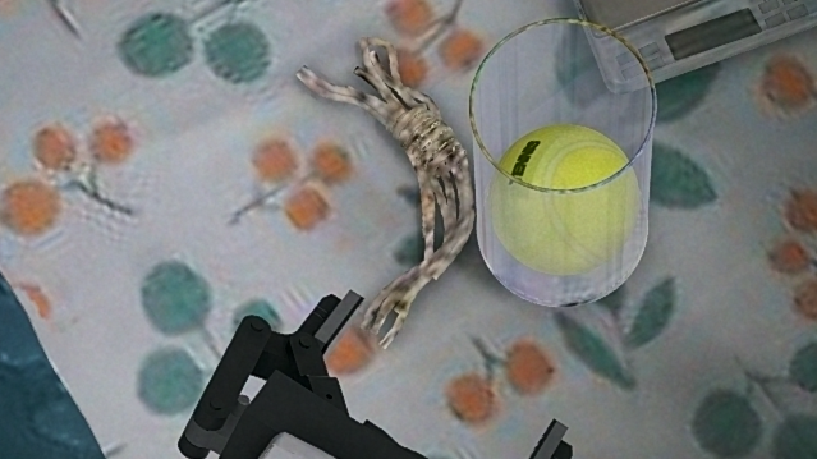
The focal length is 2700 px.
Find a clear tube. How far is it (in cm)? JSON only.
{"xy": [586, 256], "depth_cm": 115.9}
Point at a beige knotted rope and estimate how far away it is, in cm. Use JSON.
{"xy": [445, 147], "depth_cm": 124.4}
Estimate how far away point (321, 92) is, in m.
1.255
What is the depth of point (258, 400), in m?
0.876
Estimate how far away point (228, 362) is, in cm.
97.9
